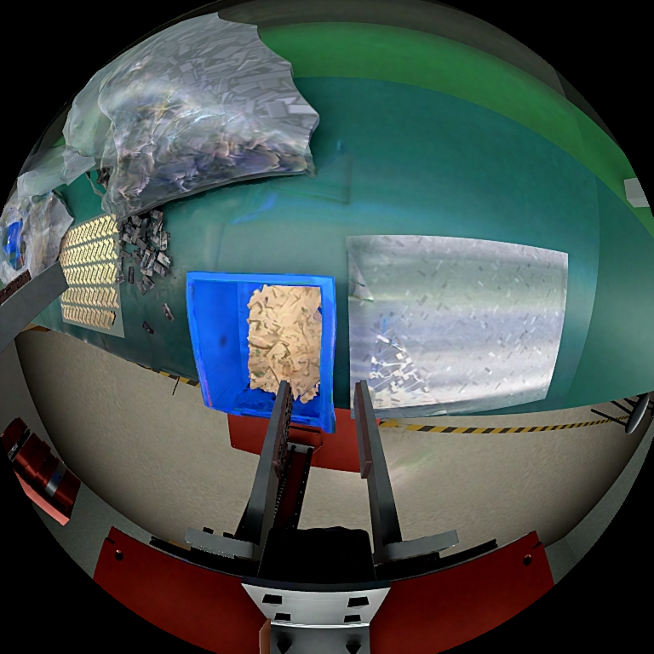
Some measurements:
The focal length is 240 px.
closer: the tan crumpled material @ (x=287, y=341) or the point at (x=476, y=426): the tan crumpled material @ (x=287, y=341)
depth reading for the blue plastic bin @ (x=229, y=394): 0.208 metres
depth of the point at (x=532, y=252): 0.173 metres
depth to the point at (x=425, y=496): 1.203 metres
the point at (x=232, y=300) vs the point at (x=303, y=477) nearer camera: the point at (x=232, y=300)
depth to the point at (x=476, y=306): 0.190 metres
